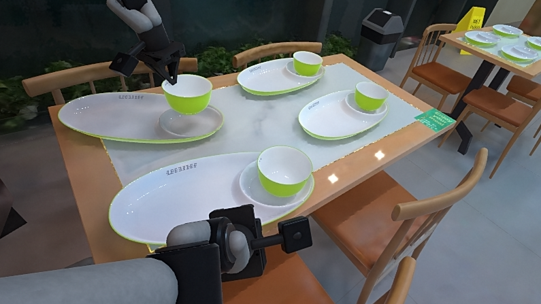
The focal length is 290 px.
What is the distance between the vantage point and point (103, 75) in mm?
980

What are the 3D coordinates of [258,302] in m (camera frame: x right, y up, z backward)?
(-0.024, -0.397, -0.788)

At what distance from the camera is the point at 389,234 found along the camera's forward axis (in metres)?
0.96

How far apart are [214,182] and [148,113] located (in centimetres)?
33.0

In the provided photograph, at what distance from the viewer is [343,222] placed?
3.295 feet

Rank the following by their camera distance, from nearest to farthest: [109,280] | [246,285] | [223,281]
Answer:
[109,280], [223,281], [246,285]

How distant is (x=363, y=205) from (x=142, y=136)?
2.536 feet

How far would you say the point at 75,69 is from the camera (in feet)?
3.03

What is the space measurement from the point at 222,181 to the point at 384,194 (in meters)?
0.75

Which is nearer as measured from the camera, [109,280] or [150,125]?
[109,280]

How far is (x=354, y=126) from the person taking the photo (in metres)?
0.86

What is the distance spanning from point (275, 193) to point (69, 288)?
0.41 metres

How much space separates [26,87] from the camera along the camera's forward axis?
33.73 inches

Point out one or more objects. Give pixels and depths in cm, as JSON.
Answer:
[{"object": "oval divided plate", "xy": [338, 124], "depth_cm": 86.2}, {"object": "wooden chair", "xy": [385, 226], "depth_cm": 98.8}]

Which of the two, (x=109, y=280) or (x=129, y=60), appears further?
(x=129, y=60)

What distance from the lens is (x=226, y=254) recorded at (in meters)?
0.31

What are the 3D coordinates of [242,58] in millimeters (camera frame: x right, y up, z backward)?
(-103, 381, -1165)

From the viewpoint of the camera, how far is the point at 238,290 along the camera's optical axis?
32.22 inches
